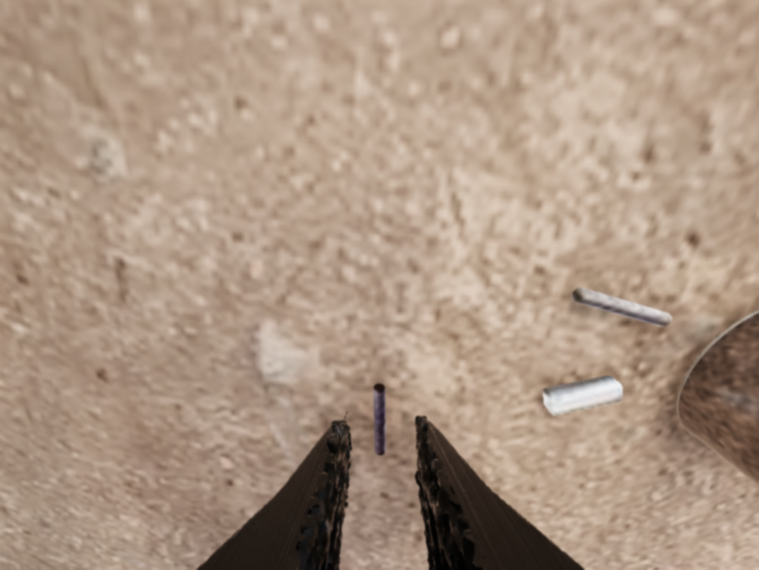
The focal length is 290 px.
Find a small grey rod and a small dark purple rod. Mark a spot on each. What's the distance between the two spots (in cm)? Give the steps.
Small grey rod: at (607, 304), depth ≈ 8.4 cm
Small dark purple rod: at (381, 417), depth ≈ 9.6 cm
Gap in the image plane ≈ 7.6 cm
Depth gap = 9.6 - 8.4 = 1.2 cm
Straight-line distance = √(gap in the image plane² + depth gap²) = √(7.6² + 1.2²) = 7.7 cm
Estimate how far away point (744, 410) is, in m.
0.08
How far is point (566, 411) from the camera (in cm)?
9.3
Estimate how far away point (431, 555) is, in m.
0.07
